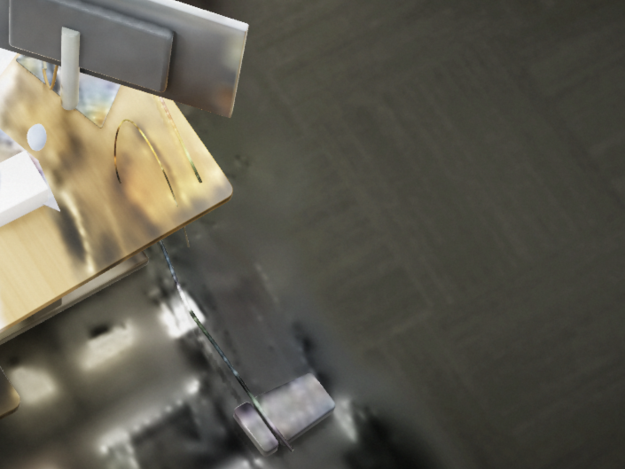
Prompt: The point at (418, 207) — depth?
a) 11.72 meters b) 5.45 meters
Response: b

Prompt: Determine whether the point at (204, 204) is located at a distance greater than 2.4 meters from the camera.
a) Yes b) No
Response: a

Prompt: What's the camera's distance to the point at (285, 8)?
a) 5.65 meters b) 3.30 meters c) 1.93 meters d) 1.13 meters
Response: a

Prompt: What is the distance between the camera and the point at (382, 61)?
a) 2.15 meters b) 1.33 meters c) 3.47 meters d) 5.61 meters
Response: d

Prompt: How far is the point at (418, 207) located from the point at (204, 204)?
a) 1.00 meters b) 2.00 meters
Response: a

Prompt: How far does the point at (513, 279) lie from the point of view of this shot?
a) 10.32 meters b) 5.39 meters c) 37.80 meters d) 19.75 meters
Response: b

